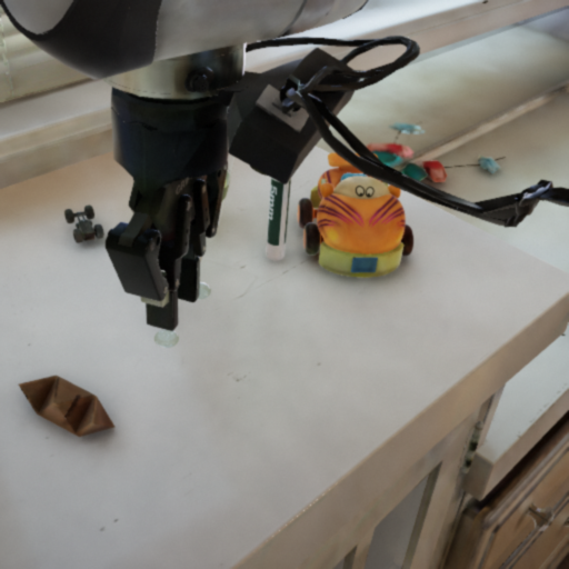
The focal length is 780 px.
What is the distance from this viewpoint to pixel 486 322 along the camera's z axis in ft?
2.144

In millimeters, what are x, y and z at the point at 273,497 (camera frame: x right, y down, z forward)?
(-7, 134, 493)

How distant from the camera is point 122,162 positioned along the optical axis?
1.575 feet

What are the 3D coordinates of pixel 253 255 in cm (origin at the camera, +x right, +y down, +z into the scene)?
(-2.7, -2.6, 70.5)

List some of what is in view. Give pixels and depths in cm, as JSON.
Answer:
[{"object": "orange toy car", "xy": [369, 249], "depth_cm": 67.4}, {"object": "small black toy", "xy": [83, 233], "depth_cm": 68.9}, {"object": "green marker", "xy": [281, 223], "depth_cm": 67.7}]

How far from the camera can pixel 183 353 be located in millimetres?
593

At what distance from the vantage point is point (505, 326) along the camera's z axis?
2.139 feet

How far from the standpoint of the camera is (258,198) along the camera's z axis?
786 mm

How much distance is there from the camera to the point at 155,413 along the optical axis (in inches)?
21.31

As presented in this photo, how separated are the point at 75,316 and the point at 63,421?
0.120m

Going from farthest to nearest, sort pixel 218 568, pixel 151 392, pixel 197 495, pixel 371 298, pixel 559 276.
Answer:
pixel 559 276 → pixel 371 298 → pixel 151 392 → pixel 197 495 → pixel 218 568

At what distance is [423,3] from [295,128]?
79.0 cm

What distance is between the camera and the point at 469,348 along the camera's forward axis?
2.051ft

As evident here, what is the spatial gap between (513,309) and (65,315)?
373 millimetres

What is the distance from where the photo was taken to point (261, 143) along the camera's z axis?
1.348ft

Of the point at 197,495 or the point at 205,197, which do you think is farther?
the point at 205,197

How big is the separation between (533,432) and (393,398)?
387 millimetres

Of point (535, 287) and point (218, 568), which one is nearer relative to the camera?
point (218, 568)
